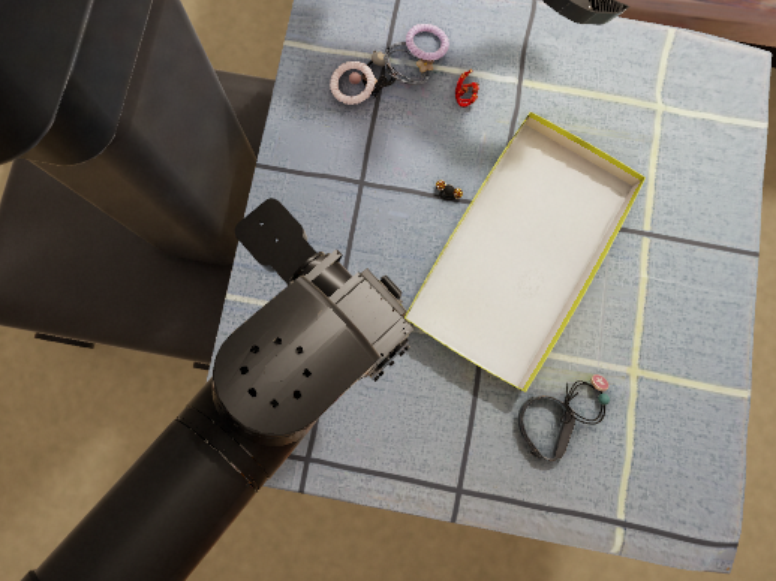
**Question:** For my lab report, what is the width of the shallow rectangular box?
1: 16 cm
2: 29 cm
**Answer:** 1

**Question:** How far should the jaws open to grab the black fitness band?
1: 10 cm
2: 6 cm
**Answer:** 2

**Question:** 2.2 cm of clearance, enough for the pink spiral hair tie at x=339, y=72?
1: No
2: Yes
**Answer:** 1

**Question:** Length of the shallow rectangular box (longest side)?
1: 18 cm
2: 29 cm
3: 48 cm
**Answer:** 2

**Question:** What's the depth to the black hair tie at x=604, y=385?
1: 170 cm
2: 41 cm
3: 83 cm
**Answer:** 3

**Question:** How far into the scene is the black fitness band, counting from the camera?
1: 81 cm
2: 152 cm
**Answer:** 1

